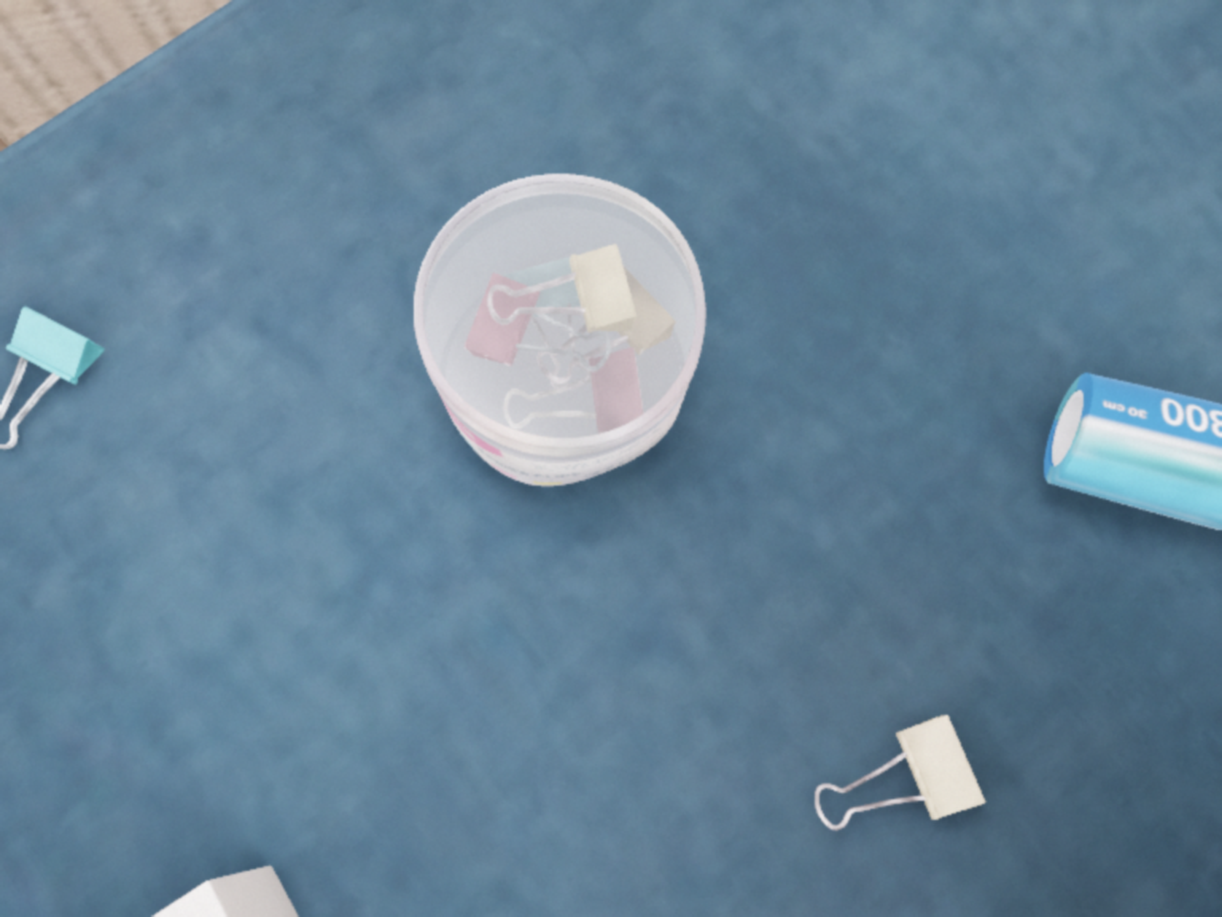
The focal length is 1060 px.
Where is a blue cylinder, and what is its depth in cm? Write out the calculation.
Pixel: (1125, 435)
Edges: (1129, 505), (1158, 390)
Span in pixels = √((1158 - 1129)² + (505 - 390)²) = 119 px
True span ≈ 4.3 cm
Depth = focal length × true span / span in pixels = 1060 × 4.3 / 119 = 38.3 cm
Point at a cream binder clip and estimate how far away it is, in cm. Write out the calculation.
Pixel: (944, 784)
Edges: (817, 814), (967, 757)
Span in pixels = √((967 - 817)² + (814 - 757)²) = 160 px
True span ≈ 5.5 cm
Depth = focal length × true span / span in pixels = 1060 × 5.5 / 160 = 36.4 cm
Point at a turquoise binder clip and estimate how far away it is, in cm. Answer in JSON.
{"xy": [31, 333], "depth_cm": 41.9}
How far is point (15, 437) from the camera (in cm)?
41.4
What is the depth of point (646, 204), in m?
0.370
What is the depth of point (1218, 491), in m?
0.368
